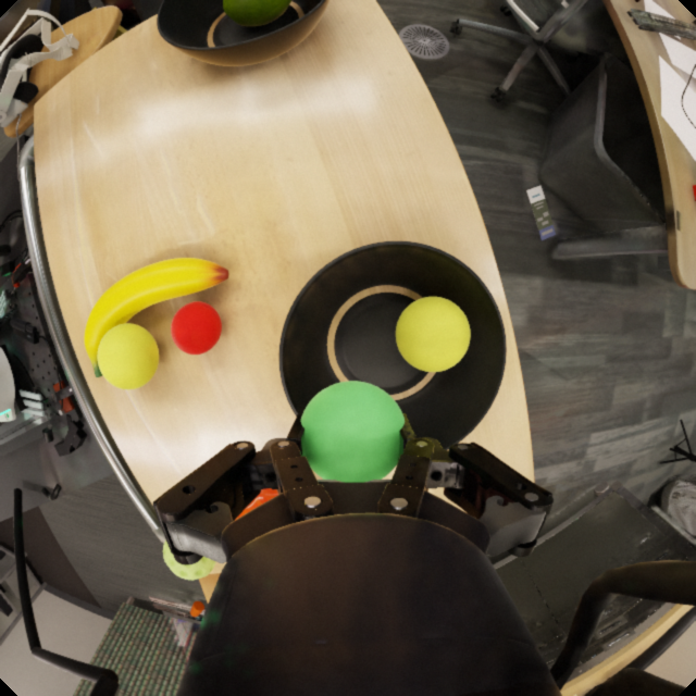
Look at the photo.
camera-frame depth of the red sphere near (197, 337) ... 24.3 centimeters
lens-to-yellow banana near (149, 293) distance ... 24.5 centimeters
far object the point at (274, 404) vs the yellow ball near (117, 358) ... The point at (274, 404)
